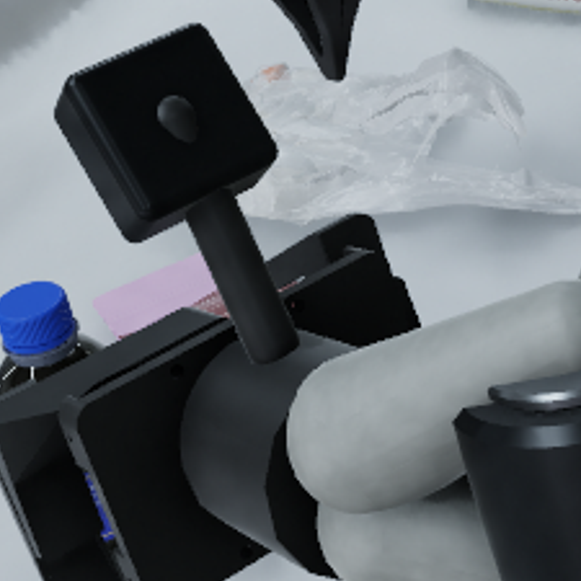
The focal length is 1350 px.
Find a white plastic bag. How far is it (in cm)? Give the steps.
Position in the image: (362, 132)
Endpoints: (418, 64), (425, 208)
Size in the image = sqrt((425 - 418)**2 + (208 - 64)**2) = 144 px
Actual size ~ 8.9 cm
Distance from the camera = focal length * actual size / size in the image = 1350 * 8.9 / 144 = 83.4 cm
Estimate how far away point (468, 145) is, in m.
0.915
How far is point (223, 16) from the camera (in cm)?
119.5
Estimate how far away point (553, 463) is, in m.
0.268
